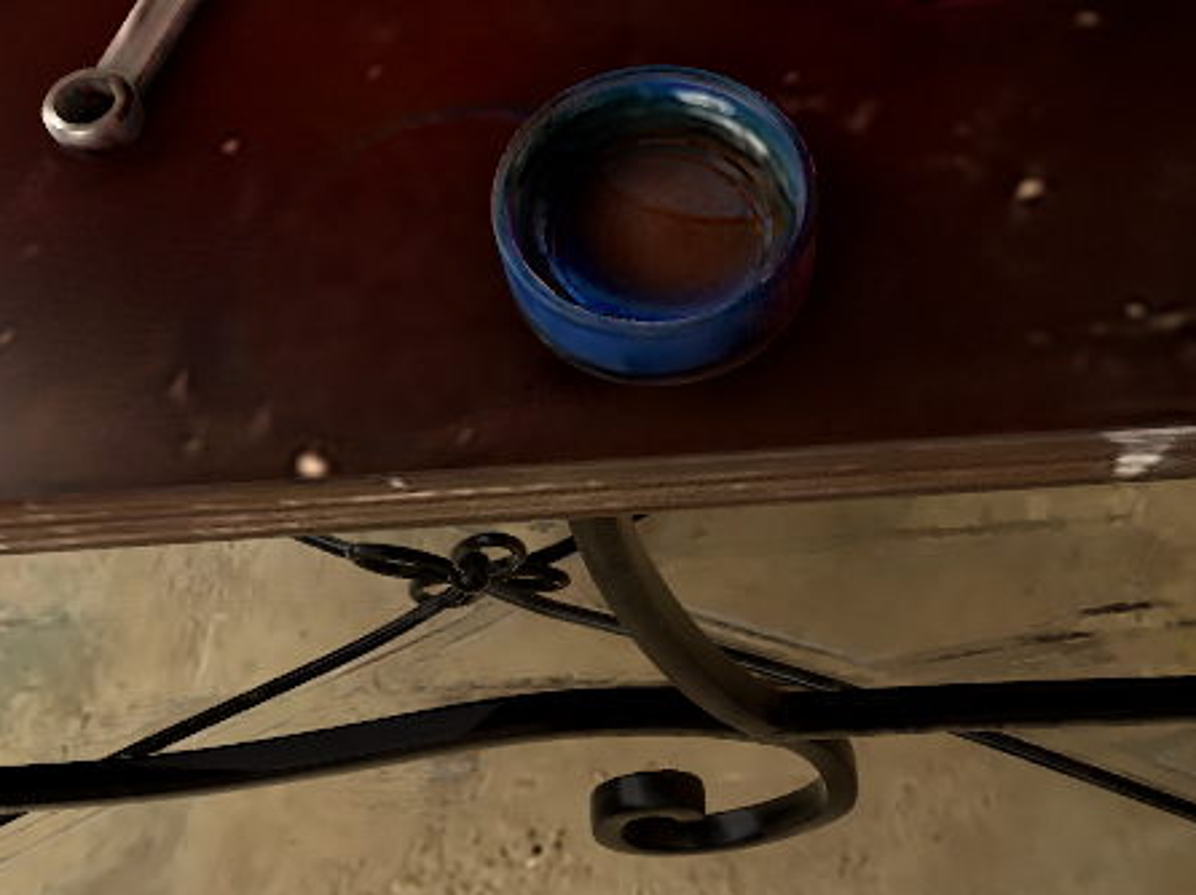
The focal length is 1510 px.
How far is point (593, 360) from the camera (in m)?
0.196
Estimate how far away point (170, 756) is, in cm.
31.9
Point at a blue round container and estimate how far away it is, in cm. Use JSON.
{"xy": [682, 167], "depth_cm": 21.3}
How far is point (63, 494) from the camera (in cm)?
19.4
